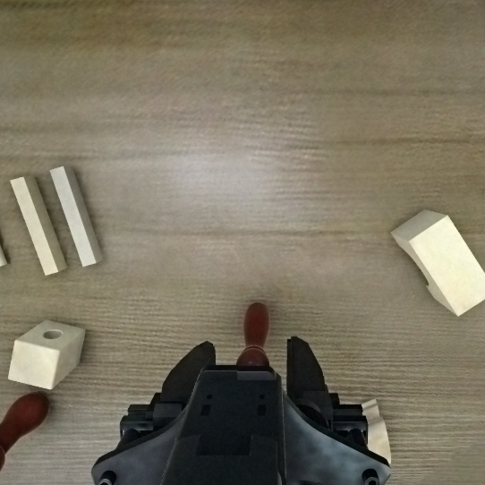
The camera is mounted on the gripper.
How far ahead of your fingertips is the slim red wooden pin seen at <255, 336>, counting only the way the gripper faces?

about 14mm

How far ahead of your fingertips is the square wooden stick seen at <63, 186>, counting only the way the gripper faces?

about 47mm

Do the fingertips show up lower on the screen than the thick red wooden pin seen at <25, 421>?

no

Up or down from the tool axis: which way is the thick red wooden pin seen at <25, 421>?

down

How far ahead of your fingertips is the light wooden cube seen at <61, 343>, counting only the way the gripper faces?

about 35mm

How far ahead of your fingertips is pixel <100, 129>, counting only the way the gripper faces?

about 57mm

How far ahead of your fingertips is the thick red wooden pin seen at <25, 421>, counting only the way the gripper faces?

about 37mm

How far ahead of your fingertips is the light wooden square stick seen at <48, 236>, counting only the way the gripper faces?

about 49mm

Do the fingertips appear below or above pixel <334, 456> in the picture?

above

